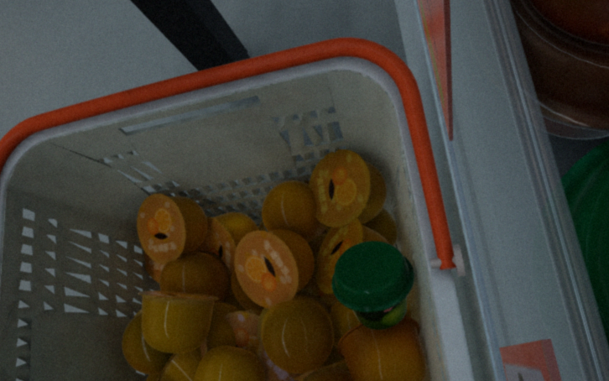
Find the depth of the yellow jelly cup at pixel column 286, row 342. Give it in cm. Number only. -> 41.6
how far the yellow jelly cup at pixel column 286, row 342 from the spot at pixel column 590, row 112
Give it in cm. Number only. -> 34.0
The spot at pixel column 255, row 258 or the spot at pixel column 590, row 112, farther from camera? -> spot at pixel column 255, row 258
distance camera the spot at pixel column 165, row 169
Give it in cm. Number only. -> 47.8
how far between the spot at pixel column 237, row 175 and the spot at pixel column 179, row 277
Give it in cm. Number only. -> 10.7
